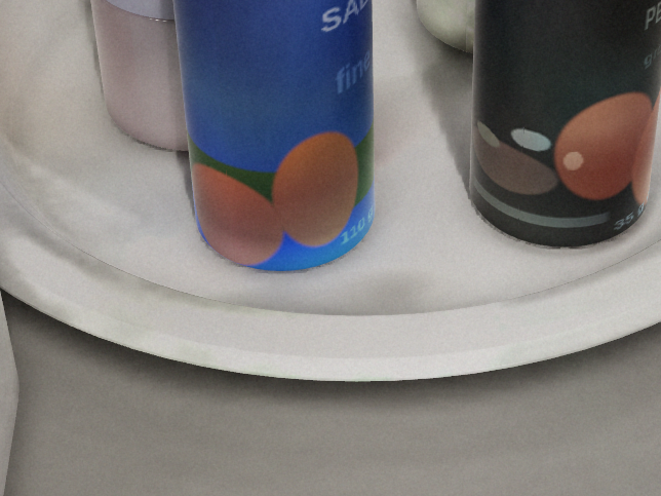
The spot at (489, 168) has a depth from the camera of 14.5 inches.
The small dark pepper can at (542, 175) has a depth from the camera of 14.1 inches.
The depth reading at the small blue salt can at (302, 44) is 12.9 inches.
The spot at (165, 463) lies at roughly 13.0 inches from the camera.
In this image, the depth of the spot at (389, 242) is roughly 14.7 inches.
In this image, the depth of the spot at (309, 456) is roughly 13.0 inches.
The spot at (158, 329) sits 13.0 inches from the camera.
